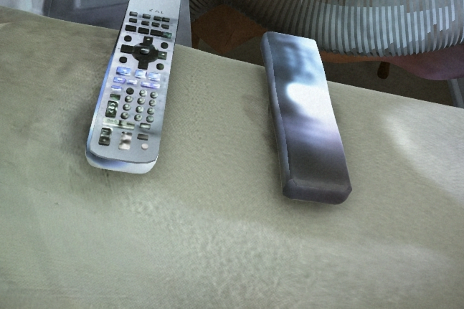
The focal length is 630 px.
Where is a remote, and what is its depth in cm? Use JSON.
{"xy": [133, 150], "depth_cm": 44.5}
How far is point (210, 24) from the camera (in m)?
1.175
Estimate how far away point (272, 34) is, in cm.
57.3
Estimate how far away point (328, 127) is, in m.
0.500
